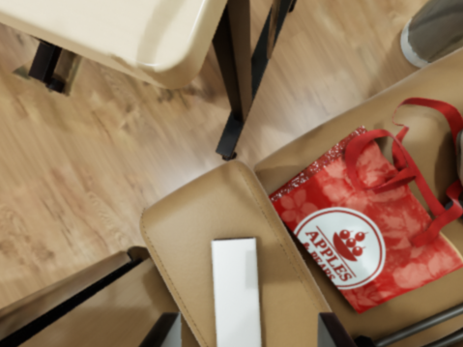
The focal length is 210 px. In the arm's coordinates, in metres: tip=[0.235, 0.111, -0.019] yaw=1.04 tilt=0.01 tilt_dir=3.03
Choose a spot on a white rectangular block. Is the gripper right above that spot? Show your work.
White rectangular block: at (232, 336)
Going straight down, the gripper lands at: (251, 274)
Gap right in the picture ≈ -0.014 m
Gap up in the picture ≈ -0.045 m
Picture right, in the arm's axes = (cos(yaw), sin(yaw)) = (cos(1.04), sin(1.04)) = (0.506, 0.862)
Picture up, in the arm's axes = (-sin(yaw), cos(yaw)) = (-0.862, 0.506)
Move = gap right × picture right + gap up × picture up = -0.014 × (0.506, 0.862) + (-0.045) × (-0.862, 0.506) = (0.032, -0.035) m
Target = tip + move = (0.235, 0.111) + (0.032, -0.035) = (0.267, 0.076) m
Distance to move = √(0.032² + (-0.035)²) = 0.047 m
Lined up (within 0.02 m)? 0.047 ≥ 0.02, so no
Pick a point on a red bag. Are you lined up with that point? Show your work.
Red bag: at (368, 261)
Going straight down, the gripper lands at: (251, 274)
Gap right in the picture ≈ 0.202 m
Gap up in the picture ≈ -0.070 m (measured in the arm's xy plane; from this camera angle, the point appears above the landing spot)
Picture right, in the arm's axes = (cos(yaw), sin(yaw)) = (cos(1.04), sin(1.04)) = (0.506, 0.862)
Picture up, in the arm's axes = (-sin(yaw), cos(yaw)) = (-0.862, 0.506)
Move = gap right × picture right + gap up × picture up = 0.202 × (0.506, 0.862) + (-0.070) × (-0.862, 0.506) = (0.163, 0.139) m
Target = tip + move = (0.235, 0.111) + (0.163, 0.139) = (0.398, 0.250) m
Distance to move = √(0.163² + 0.139²) = 0.214 m
Lined up (within 0.02 m)? 0.214 ≥ 0.02, so no
